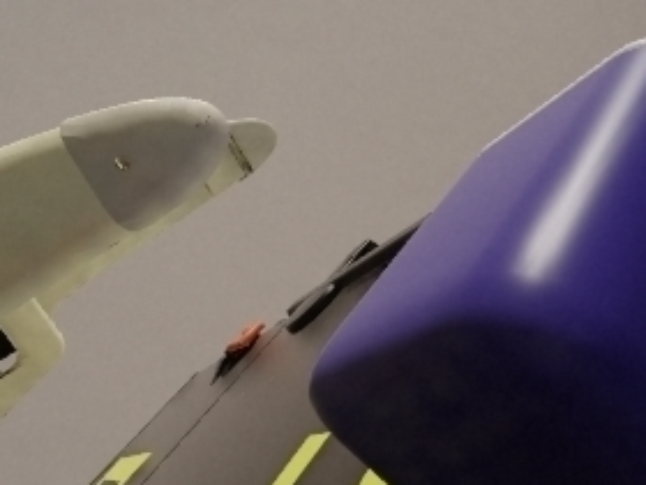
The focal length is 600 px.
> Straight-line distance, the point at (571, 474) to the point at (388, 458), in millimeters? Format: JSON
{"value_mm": 23}
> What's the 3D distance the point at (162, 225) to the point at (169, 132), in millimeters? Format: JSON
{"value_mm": 70}
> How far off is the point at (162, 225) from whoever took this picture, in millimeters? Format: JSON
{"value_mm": 137}
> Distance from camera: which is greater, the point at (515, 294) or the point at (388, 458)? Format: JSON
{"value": "point at (388, 458)"}
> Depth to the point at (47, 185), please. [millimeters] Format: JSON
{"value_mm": 69}
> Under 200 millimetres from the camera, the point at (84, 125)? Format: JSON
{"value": true}
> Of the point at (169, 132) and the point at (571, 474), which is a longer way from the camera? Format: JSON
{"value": "point at (169, 132)"}
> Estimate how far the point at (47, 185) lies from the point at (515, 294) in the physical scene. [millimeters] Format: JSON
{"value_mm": 51}
